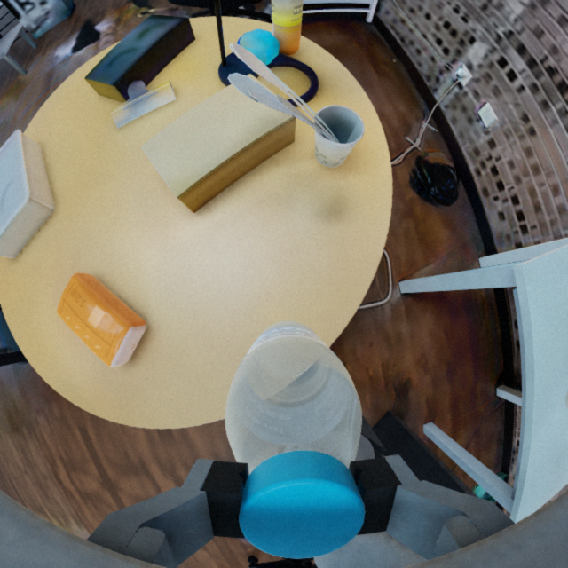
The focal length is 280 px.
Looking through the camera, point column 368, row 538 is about 7.1 in away.
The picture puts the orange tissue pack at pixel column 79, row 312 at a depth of 14.8 in.
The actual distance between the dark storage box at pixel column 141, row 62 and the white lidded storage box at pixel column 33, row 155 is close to 13.4 in.
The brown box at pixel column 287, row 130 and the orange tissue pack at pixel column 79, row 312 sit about 18.1 in from each other.
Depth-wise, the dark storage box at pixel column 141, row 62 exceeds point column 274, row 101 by 5.6 in.
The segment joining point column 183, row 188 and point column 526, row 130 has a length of 49.7 in.
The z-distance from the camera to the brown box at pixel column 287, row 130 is 16.1 in.
